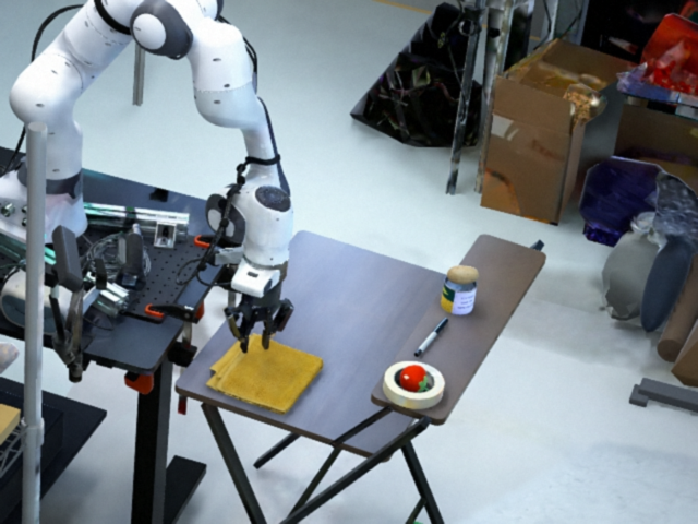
The estimated depth of the beige potato seen at <456, 274> from the camera is 442 cm.
Seen from the camera, the cream tape roll seen at <424, 403> lies at a depth of 419 cm.
Of the yellow towel seen at <284, 381> and point <470, 199>, the shallower in depth is the yellow towel seen at <284, 381>.
Between point <390, 386> and the cream tape roll seen at <424, 403>, the distance is 7 cm.
The nearer to the camera, of the red tomato toy seen at <414, 378> and point <671, 511>, is the red tomato toy seen at <414, 378>.
